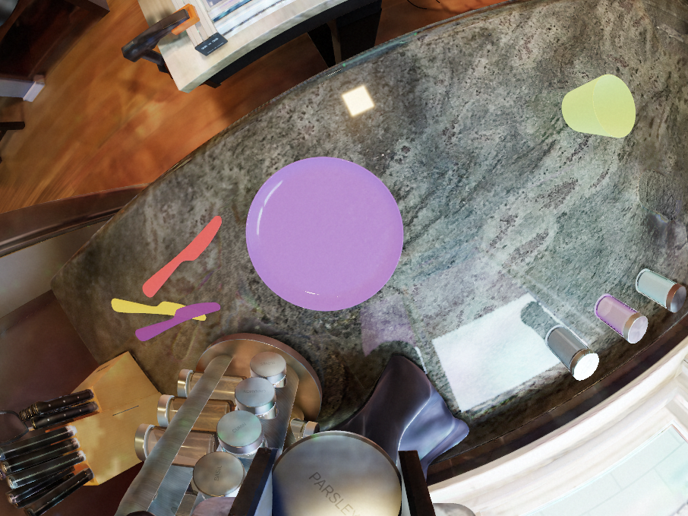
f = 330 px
Find the depth of the spice jar @ (257, 400). [millimeters]
approx. 313 mm
The wooden knife block @ (118, 416) — depth in millimeters?
approx. 374 mm
How far does the yellow green cup @ (598, 101) lie from the point of view of this shot in millimeters?
approx. 315 mm
What distance separates the purple plate @ (301, 226) from the camera in millimeters?
approx. 400 mm
Compute the depth of pixel (449, 413) in camera coordinates. [millimeters]
approx. 454 mm
Looking at this photo, what's the depth of pixel (199, 514) in millimeters?
approx. 68 mm
From where this photo was taken, how far away is pixel (341, 478) in millimeters?
approx. 88 mm
